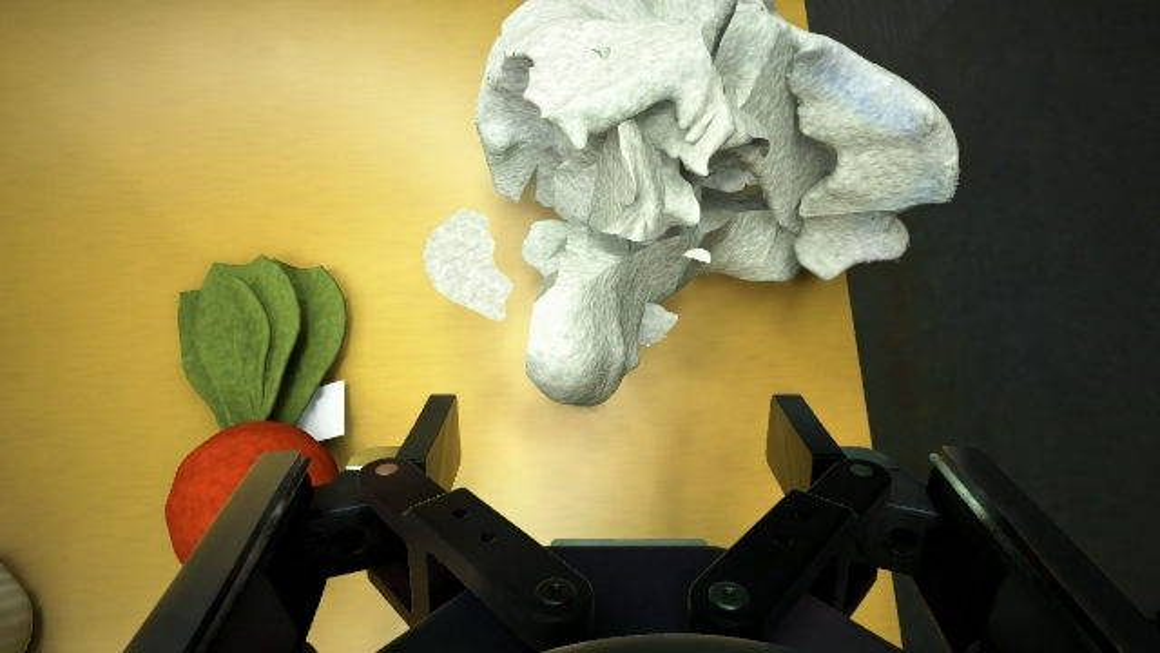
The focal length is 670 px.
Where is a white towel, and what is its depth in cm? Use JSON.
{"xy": [602, 109], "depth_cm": 20.7}
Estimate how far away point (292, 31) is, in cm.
36.1
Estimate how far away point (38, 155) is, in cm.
33.8
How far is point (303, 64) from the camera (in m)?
0.36
